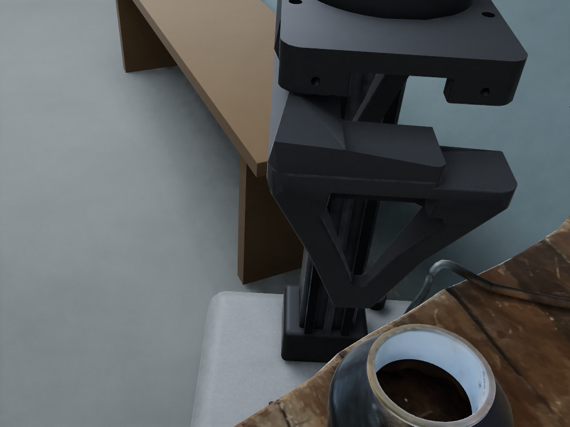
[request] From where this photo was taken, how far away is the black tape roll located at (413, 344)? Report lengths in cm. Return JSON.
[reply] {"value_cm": 26.6}
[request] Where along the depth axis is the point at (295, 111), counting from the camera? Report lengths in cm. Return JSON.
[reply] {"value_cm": 15.6}
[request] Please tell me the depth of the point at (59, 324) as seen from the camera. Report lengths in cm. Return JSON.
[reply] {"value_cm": 142.2}
